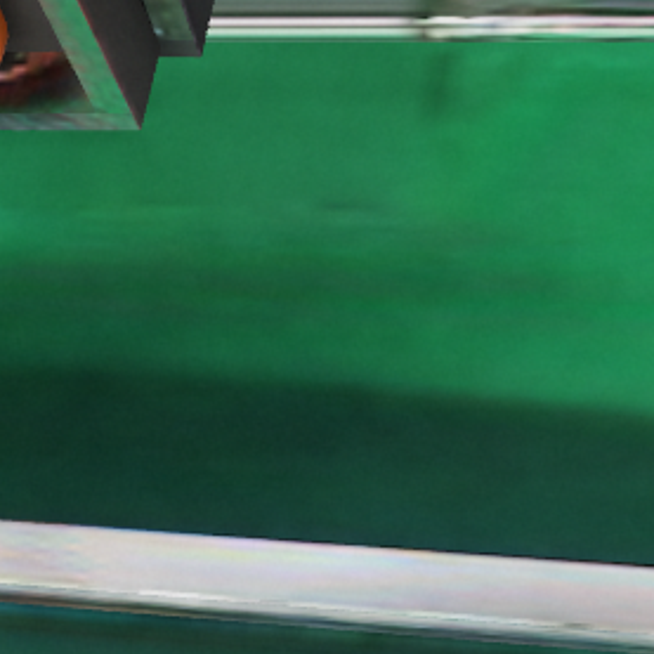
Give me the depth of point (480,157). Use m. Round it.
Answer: About 0.65m.
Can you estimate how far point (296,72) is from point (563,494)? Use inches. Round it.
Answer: About 9in.
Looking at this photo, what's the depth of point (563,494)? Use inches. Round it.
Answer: 23in.
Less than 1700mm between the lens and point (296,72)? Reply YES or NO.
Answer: YES.
